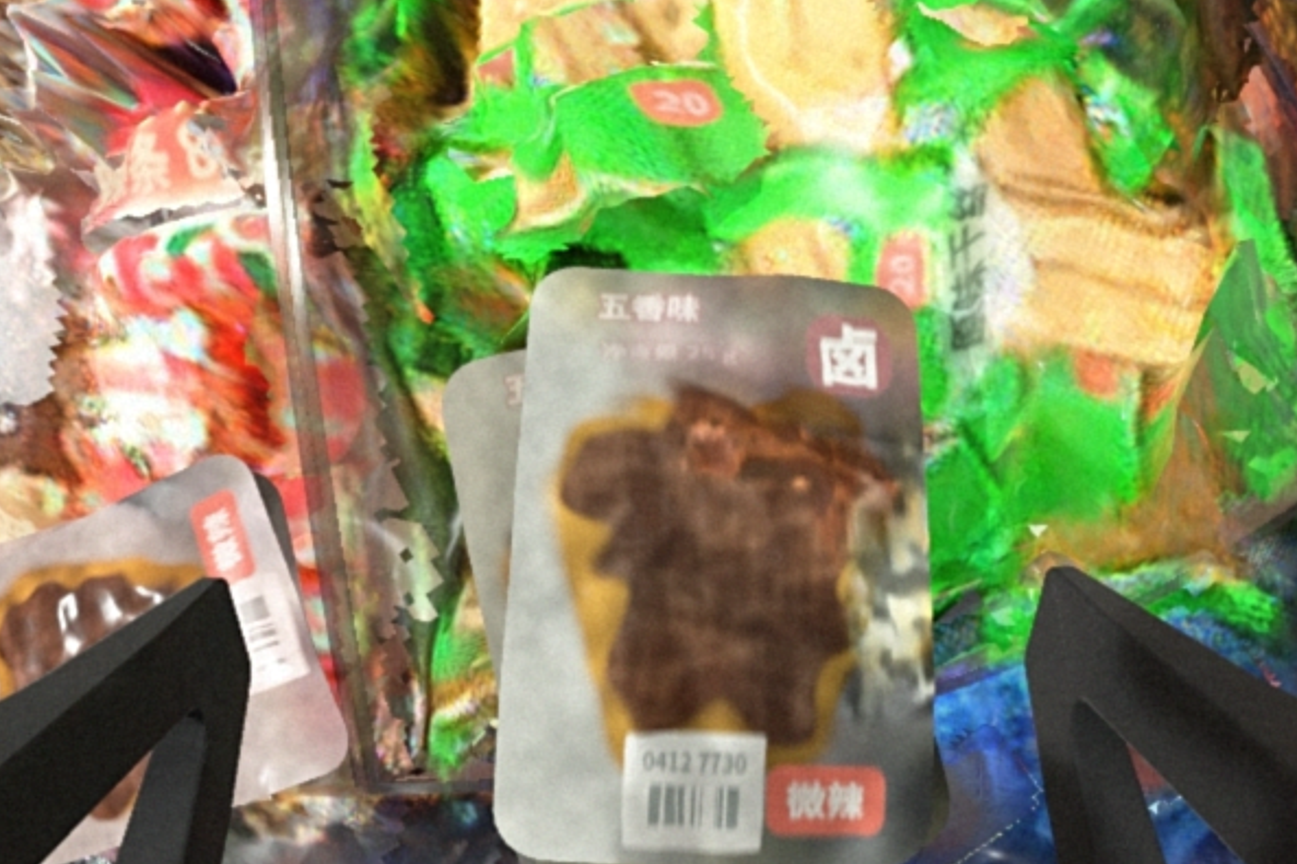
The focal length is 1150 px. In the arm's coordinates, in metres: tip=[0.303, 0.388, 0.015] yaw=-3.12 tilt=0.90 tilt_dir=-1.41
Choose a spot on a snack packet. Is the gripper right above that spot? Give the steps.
Snack packet: pixel (5, 294)
Where the gripper would land: (717, 690)
Gap right in the image ≈ -0.166 m
Gap up in the image ≈ 0.094 m
Image right, in the arm's axes = (cos(yaw), sin(yaw)) = (cos(-3.12), sin(-3.12)) = (-1.000, -0.022)
Image up, in the arm's axes = (-sin(yaw), cos(yaw)) = (0.022, -1.000)
Move = gap right · image right + gap up · image up = -0.166 · (-1.000, -0.022) + 0.094 · (0.022, -1.000) = (0.168, -0.090) m
New position = tip + move = (0.303, 0.388) + (0.168, -0.090) = (0.471, 0.298) m
Distance to move = √(0.168² + (-0.090)²) = 0.191 m
Lined up (within 0.02 m)? 0.191 ≥ 0.02, so no
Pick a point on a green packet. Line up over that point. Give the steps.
Green packet: pixel (611, 149)
Where the gripper would land: (717, 690)
Gap right in the image ≈ -0.020 m
Gap up in the image ≈ 0.114 m
Image right, in the arm's axes = (cos(yaw), sin(yaw)) = (cos(-3.12), sin(-3.12)) = (-1.000, -0.022)
Image up, in the arm's axes = (-sin(yaw), cos(yaw)) = (0.022, -1.000)
Move = gap right · image right + gap up · image up = -0.020 · (-1.000, -0.022) + 0.114 · (0.022, -1.000) = (0.023, -0.114) m
New position = tip + move = (0.303, 0.388) + (0.023, -0.114) = (0.326, 0.274) m
Distance to move = √(0.023² + (-0.114)²) = 0.116 m
Lined up before moving (within 0.02 m)? 0.116 ≥ 0.02, so no
